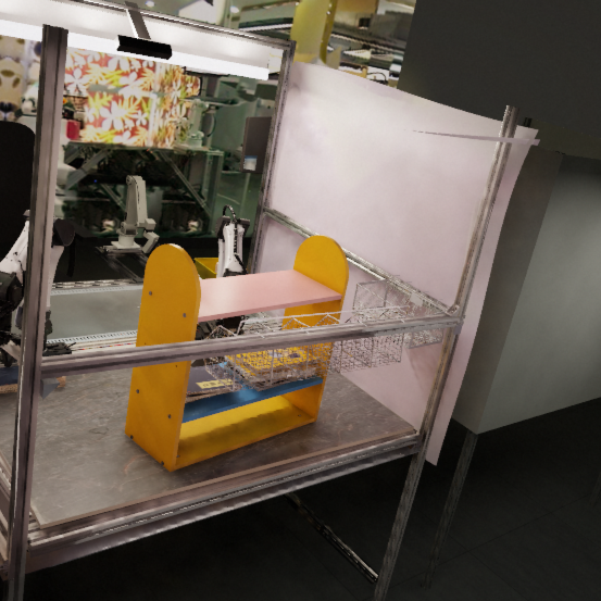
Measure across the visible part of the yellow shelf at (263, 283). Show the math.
Real size ≈ 55.5 cm
Edge pixels: (141, 296), (348, 274)
Size in pixels = sqrt((348 - 141)^2 + (296 - 274)^2) = 208 px
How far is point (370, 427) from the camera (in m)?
2.226
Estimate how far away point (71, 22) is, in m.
2.098
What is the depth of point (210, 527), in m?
2.798
